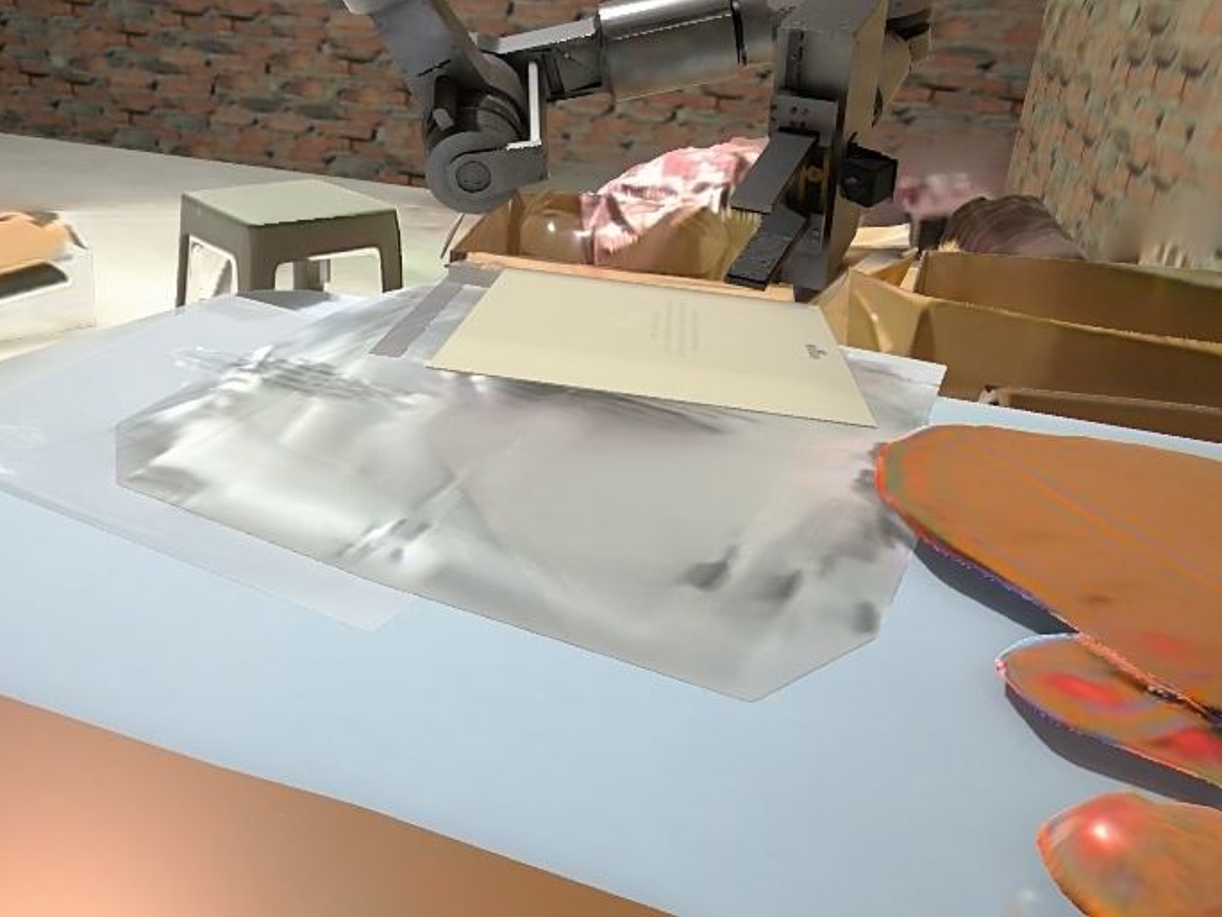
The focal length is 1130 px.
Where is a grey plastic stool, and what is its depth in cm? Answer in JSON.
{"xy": [302, 218], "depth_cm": 177.4}
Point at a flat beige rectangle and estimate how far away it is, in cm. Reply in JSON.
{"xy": [576, 336], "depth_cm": 46.9}
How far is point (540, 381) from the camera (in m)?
0.419
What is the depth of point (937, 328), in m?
1.219
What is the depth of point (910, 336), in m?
1.234
